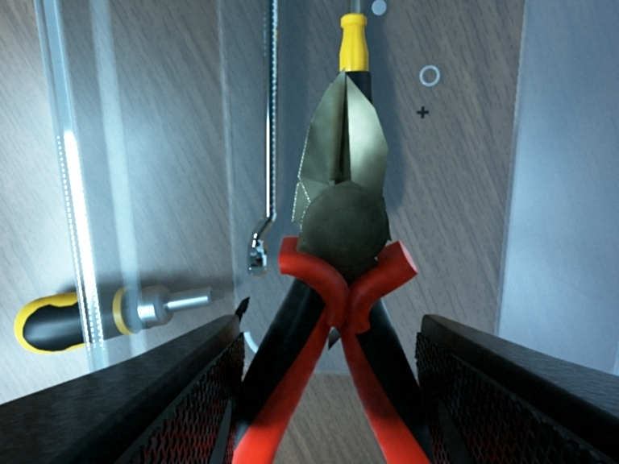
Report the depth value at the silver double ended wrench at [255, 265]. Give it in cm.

22.0 cm

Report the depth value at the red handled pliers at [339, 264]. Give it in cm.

7.3 cm

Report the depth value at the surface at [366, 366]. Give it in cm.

7.6 cm

